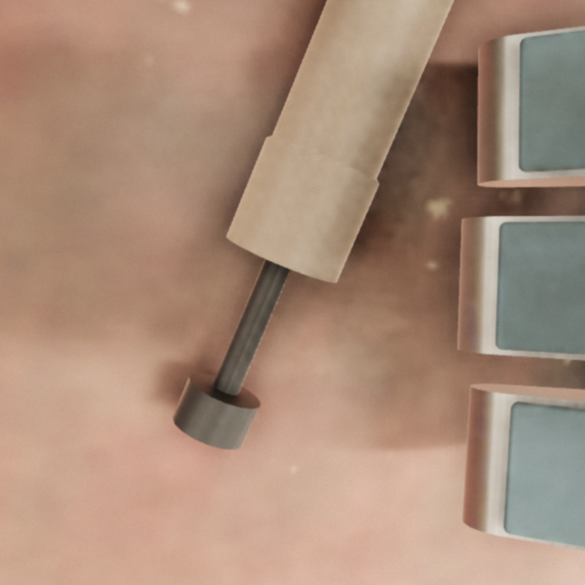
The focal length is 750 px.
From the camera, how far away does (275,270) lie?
130 mm

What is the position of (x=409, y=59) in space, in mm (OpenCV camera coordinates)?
(18, -37, 120)

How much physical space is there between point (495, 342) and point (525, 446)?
1.9 cm

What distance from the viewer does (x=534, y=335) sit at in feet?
0.420

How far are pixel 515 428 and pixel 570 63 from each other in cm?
6.0

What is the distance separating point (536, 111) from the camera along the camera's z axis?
125 millimetres

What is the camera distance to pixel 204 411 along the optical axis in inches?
5.10

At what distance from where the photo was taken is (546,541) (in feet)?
0.411

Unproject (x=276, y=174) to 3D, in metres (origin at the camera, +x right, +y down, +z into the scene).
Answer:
(-0.003, -0.019, 0.122)

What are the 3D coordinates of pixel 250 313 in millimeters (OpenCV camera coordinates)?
(-7, 4, 132)

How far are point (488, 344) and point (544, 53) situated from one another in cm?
5.0

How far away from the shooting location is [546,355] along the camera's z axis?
0.130 m

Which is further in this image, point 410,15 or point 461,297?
point 461,297

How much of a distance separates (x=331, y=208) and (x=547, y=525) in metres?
0.063

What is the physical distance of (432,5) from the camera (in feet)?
0.390

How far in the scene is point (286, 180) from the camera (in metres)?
0.121

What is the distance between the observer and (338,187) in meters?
0.121

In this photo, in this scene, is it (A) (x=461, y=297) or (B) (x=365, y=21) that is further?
(A) (x=461, y=297)
